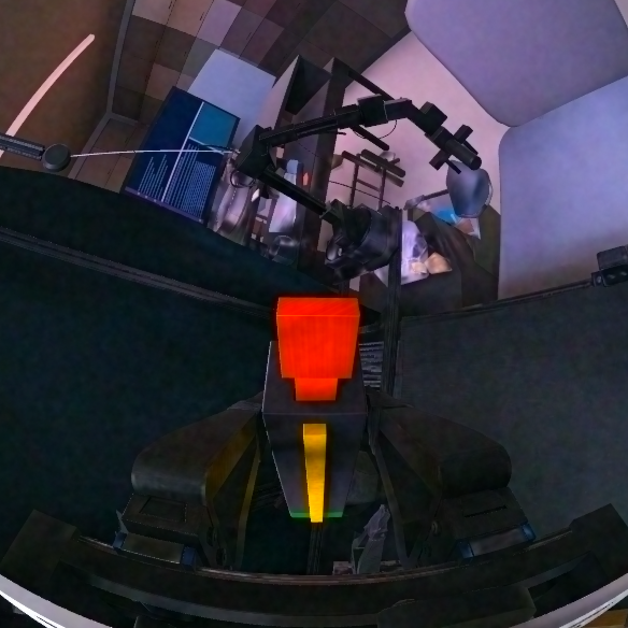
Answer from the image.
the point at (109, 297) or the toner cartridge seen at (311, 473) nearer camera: The toner cartridge seen at (311, 473).
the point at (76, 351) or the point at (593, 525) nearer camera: The point at (593, 525).
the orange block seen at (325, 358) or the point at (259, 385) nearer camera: The orange block seen at (325, 358).
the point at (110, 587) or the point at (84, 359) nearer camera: The point at (110, 587).
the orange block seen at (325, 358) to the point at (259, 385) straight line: 61.6 cm.
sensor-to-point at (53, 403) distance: 44.4 cm.
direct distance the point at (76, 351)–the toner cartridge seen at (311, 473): 54.4 cm.
